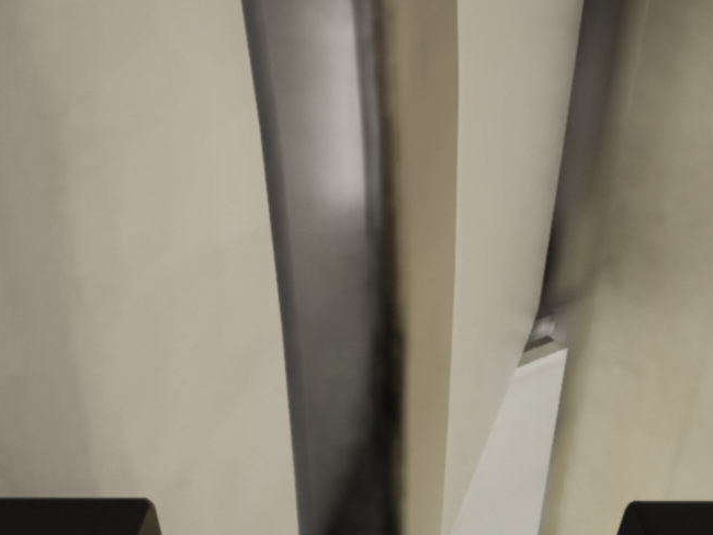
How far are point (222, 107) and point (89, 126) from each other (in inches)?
1.67

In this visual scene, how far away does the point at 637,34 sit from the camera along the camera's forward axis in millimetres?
770

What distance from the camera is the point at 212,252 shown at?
0.577ft

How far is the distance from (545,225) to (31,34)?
0.676 meters

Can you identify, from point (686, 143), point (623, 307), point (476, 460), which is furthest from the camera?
point (623, 307)

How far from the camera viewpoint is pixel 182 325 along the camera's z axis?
0.170m

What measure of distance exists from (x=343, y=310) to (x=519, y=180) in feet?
1.532

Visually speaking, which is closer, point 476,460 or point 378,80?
point 378,80

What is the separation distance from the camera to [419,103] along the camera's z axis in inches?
3.87

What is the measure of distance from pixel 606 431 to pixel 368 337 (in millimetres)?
917

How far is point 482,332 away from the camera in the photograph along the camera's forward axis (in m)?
0.530

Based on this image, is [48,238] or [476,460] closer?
[48,238]

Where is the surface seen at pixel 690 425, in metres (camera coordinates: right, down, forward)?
(0.355, 0.168, 0.841)

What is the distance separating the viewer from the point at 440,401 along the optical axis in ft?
0.436

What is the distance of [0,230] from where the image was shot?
0.117 m

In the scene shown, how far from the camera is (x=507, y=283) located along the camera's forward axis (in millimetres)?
594

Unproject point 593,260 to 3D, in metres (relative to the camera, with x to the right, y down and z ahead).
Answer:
(0.264, -0.008, 0.880)

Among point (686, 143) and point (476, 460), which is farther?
point (686, 143)

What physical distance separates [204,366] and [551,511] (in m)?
0.971

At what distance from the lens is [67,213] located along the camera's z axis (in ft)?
0.426

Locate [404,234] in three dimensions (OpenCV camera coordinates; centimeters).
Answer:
(0.6, -0.4, 10.1)

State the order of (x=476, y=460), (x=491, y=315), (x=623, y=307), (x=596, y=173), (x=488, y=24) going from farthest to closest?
(x=623, y=307)
(x=596, y=173)
(x=476, y=460)
(x=491, y=315)
(x=488, y=24)

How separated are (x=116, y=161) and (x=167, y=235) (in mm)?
23
